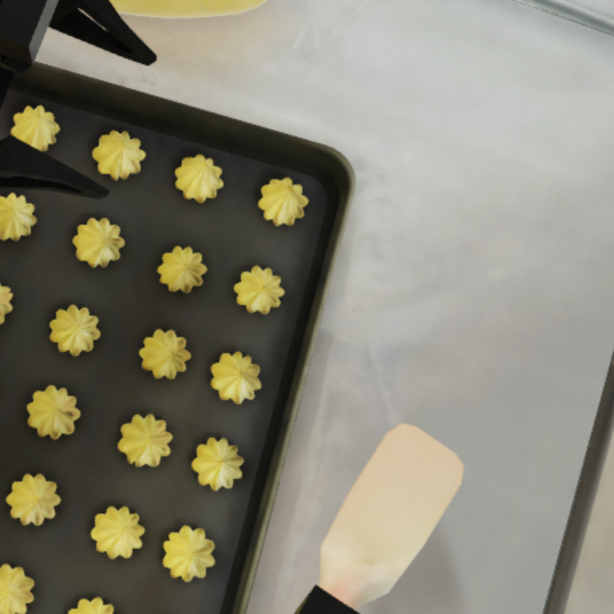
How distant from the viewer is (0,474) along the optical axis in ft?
3.395

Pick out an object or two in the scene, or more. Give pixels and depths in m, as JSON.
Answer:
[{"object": "spatula", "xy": [400, 519], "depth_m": 0.847}, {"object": "yellow dough flower", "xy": [70, 328], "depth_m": 1.044}]

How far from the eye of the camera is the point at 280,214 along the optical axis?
42.83 inches

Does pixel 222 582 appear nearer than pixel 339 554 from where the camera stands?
No

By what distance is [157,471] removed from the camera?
104.9 centimetres

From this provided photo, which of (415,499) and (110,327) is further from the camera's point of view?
(110,327)

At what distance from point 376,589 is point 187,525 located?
23.5 cm

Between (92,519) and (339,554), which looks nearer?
(339,554)

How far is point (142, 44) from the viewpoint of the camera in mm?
950

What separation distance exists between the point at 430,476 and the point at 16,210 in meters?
0.363

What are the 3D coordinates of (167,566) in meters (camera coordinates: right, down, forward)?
(-0.091, 0.170, 1.029)

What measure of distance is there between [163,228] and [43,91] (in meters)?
0.129

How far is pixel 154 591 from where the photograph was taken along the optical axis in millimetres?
1030

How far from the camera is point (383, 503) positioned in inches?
33.35

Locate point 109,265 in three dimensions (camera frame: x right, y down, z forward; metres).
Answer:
(-0.136, -0.028, 1.078)

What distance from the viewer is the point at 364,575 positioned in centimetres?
83.7

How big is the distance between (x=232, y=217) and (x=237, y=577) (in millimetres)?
248

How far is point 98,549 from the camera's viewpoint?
3.361ft
